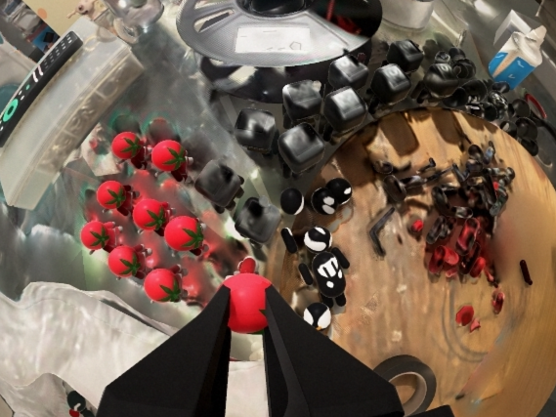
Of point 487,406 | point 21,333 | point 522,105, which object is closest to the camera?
point 21,333

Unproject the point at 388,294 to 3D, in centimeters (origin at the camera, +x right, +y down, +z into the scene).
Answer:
(8.7, 6.5, 19.0)

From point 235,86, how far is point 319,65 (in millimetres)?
88

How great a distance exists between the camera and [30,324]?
14.5 centimetres

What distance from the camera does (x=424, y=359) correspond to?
17.6 cm

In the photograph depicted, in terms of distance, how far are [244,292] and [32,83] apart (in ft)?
1.247

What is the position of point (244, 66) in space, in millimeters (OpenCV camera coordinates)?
(-32, -149, 255)

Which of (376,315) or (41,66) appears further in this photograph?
(41,66)

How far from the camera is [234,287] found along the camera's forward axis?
3.86 inches

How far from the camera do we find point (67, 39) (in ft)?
0.742

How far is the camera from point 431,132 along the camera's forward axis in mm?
215

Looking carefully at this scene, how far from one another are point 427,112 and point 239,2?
20.6 centimetres

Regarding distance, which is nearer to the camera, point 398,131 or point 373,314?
point 373,314

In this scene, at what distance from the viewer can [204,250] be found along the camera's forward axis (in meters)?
0.217

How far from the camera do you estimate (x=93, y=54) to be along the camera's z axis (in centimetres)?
22.9

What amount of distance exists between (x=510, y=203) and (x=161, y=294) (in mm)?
319

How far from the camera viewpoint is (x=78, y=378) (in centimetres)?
15.3

